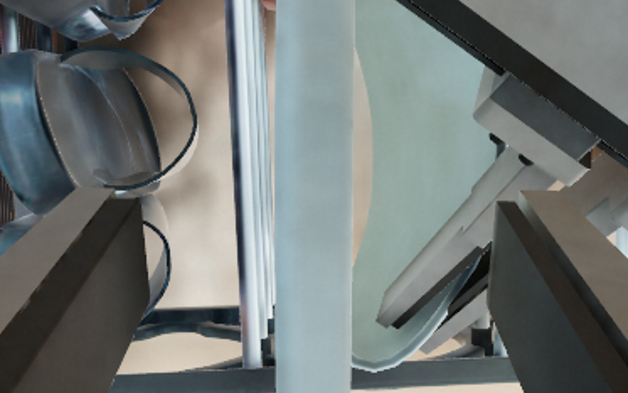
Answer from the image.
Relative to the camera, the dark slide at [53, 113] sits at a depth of 42 cm.
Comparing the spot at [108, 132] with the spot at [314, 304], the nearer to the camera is the spot at [314, 304].
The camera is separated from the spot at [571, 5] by 14 cm.
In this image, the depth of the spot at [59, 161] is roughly 39 cm.
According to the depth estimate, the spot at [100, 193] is 8 cm from the camera.
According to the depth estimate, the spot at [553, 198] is 8 cm from the camera.
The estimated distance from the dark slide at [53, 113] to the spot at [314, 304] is 39 cm.
